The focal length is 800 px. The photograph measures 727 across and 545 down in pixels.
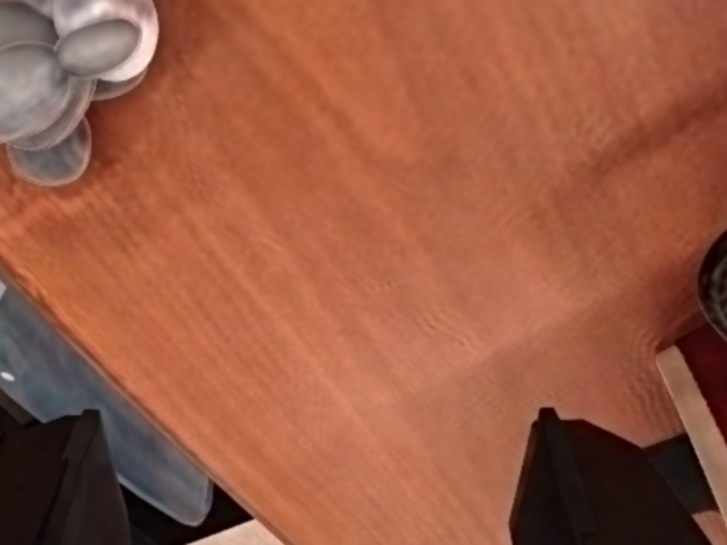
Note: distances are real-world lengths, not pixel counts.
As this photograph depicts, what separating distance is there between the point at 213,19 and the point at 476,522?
0.192 meters

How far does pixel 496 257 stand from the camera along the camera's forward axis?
0.688ft

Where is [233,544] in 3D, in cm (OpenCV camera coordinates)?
(-22.4, 47.2, 131.5)

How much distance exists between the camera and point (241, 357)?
0.226 metres

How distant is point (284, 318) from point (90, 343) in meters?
0.059

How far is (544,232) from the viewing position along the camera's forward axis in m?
0.206

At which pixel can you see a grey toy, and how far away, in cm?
[14,77], 13.5 cm

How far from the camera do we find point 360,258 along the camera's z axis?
209 millimetres

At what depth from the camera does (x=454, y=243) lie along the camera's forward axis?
20.7 cm

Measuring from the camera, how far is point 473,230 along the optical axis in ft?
0.672

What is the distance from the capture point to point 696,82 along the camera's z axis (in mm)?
182

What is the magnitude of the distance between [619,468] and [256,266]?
5.50 inches

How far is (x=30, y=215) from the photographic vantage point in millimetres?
198

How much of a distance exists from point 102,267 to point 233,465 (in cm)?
8.3

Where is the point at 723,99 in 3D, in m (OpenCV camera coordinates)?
(0.091, -0.044, 0.185)
